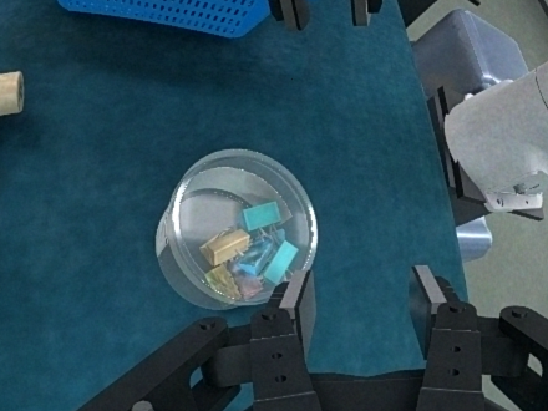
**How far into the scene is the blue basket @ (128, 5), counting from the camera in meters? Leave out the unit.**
0.312

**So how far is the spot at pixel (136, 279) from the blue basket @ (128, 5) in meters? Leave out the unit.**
0.239

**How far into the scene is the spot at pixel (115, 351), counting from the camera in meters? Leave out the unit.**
0.249

